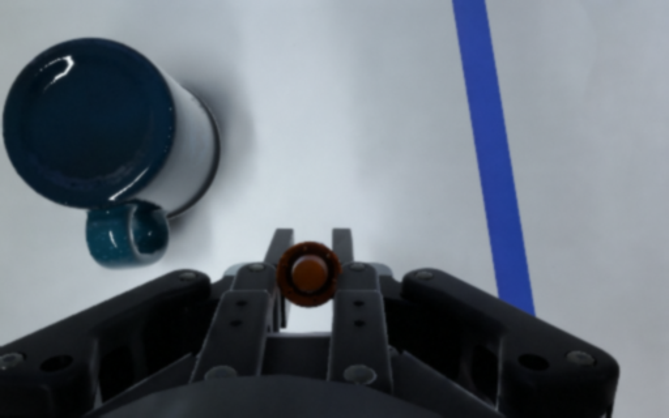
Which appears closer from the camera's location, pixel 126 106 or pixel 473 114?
pixel 126 106

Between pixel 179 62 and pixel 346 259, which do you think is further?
pixel 179 62

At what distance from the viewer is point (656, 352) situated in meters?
0.358

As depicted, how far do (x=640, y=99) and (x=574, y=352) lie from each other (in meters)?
0.332

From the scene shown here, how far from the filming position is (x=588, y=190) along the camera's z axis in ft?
1.195

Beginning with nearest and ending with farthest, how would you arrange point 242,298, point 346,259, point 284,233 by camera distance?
point 242,298
point 346,259
point 284,233

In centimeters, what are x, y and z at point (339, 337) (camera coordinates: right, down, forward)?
(0.1, 2.6, 10.4)

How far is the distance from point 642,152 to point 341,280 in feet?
1.051

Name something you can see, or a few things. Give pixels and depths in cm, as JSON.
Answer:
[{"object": "dark teal mug", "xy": [103, 124], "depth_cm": 27.7}]

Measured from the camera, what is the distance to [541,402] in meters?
0.098

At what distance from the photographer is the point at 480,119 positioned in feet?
1.205

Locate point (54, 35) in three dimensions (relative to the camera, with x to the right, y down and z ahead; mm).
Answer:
(-205, -127, 372)

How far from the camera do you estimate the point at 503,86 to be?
36.8 centimetres

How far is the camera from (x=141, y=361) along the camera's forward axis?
0.128m

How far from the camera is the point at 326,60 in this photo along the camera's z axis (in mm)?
370

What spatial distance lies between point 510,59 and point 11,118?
12.69 inches

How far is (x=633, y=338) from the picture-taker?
0.358 meters

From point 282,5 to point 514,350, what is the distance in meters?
0.329
